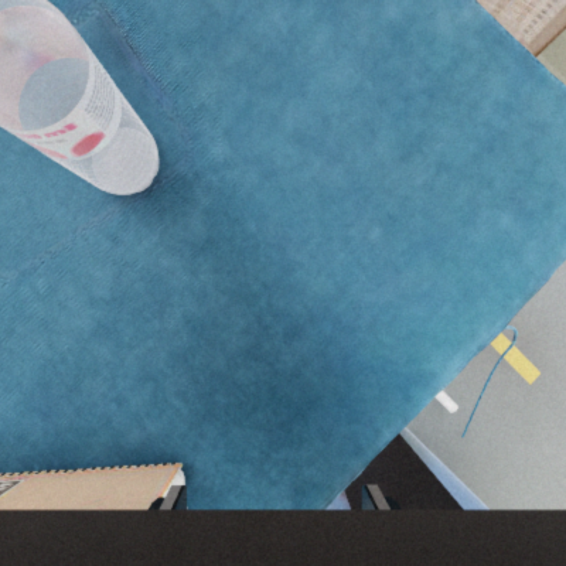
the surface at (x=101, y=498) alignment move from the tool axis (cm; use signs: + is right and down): [-13.3, 5.8]
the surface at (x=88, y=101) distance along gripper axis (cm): 1.9
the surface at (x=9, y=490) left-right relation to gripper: left
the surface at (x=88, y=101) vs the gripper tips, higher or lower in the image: higher
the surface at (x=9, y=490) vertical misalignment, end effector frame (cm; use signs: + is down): 6.6
